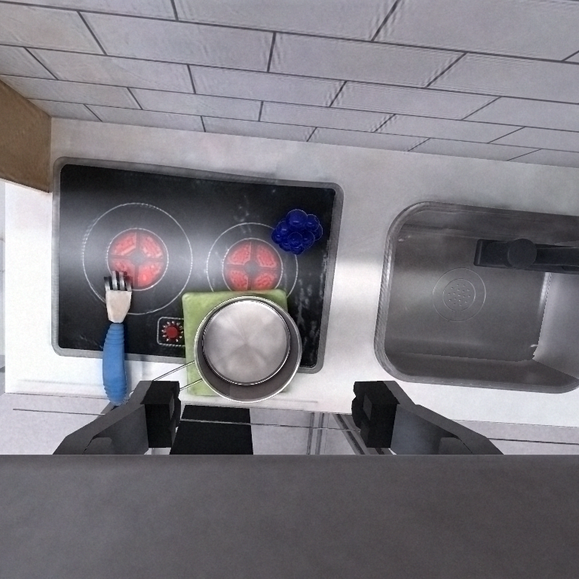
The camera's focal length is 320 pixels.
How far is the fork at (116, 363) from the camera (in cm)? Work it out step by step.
Physical size ≈ 12.2 cm
Edges: (116, 405), (117, 286)
Apparent size = sqrt((117 - 116)^2 + (405 - 286)^2) = 119 px
Distance = focal length * physical size / apparent size = 320 * 12.2 / 119 = 32.8 cm
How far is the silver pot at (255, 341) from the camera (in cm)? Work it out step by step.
Physical size ≈ 9.7 cm
Edges: (198, 327), (278, 393)
Apparent size = sqrt((278 - 198)^2 + (393 - 327)^2) = 104 px
Distance = focal length * physical size / apparent size = 320 * 9.7 / 104 = 29.8 cm
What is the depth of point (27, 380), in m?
0.335
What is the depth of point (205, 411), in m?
0.678
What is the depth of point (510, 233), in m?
0.376
